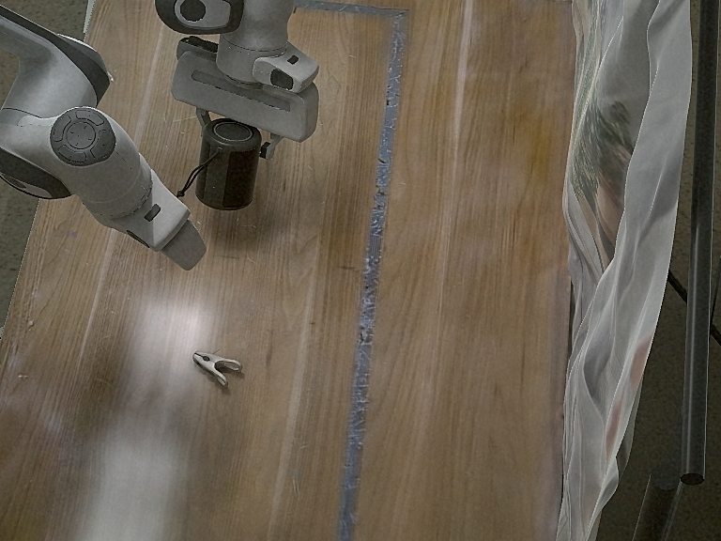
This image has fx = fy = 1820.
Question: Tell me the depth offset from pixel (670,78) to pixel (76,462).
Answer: 0.68 metres

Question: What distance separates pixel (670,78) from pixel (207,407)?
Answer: 0.93 metres

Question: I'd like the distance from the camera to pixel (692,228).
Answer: 1.50 metres

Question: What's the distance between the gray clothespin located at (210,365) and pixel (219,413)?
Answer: 0.07 metres

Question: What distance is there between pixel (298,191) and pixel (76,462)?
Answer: 0.52 metres

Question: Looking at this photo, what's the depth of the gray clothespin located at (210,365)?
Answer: 2.35 metres

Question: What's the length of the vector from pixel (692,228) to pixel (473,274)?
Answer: 0.98 metres

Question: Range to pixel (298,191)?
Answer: 2.55 metres

